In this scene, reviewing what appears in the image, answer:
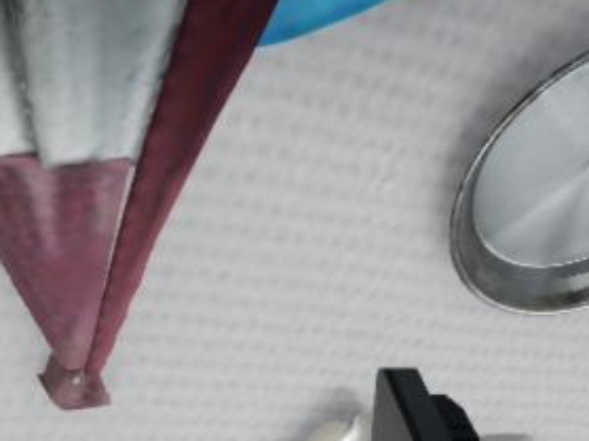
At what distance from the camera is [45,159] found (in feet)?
0.835

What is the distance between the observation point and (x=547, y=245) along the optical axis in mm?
422

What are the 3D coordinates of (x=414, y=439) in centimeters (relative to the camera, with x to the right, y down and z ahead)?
(2.0, 3.6, 16.2)

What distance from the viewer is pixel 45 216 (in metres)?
0.277

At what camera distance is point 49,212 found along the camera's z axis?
0.904ft

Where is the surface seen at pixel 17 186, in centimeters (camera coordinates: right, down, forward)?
(-8.1, -1.0, 26.6)

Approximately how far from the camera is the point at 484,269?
40.8cm

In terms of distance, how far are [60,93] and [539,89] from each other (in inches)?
7.10

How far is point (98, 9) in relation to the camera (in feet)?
0.720

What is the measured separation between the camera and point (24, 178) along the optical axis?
0.863ft

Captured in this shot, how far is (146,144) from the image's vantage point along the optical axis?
0.841ft

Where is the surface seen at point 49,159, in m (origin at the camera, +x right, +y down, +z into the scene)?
(-0.068, -0.017, 0.255)

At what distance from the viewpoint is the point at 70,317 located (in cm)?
31.9
